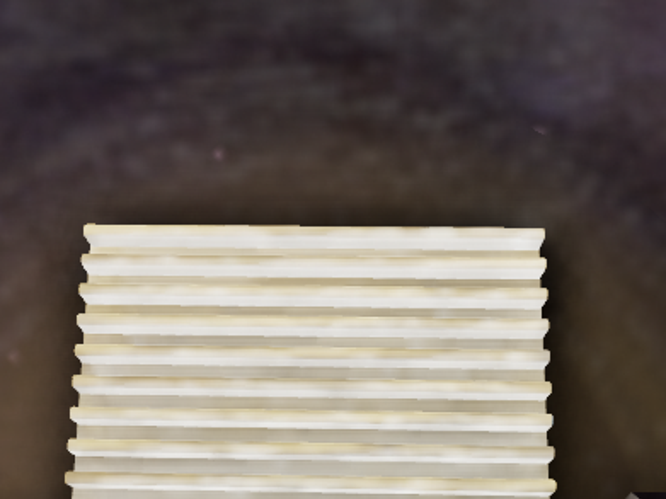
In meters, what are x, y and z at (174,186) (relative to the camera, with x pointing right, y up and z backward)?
(-0.021, 0.008, -0.160)

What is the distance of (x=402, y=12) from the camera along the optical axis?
0.15 metres

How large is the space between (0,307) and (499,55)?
7.1cm

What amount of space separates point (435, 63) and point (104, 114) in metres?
0.04

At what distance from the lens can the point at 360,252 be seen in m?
0.15

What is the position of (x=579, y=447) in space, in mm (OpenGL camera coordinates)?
(31, -25, -153)

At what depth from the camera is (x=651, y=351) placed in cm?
15.4

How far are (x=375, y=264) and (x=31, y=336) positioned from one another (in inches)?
1.80

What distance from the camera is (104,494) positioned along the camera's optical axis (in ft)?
0.48

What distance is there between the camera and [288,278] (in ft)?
0.50

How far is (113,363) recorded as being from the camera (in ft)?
0.49

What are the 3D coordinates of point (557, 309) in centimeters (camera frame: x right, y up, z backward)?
(2.9, -0.8, -15.8)

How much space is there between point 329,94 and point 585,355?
4.7cm

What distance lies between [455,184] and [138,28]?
46mm

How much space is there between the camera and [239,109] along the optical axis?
159 mm

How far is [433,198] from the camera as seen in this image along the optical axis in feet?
0.53

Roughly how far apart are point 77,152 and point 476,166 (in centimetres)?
5.2

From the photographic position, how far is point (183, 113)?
15.9 centimetres
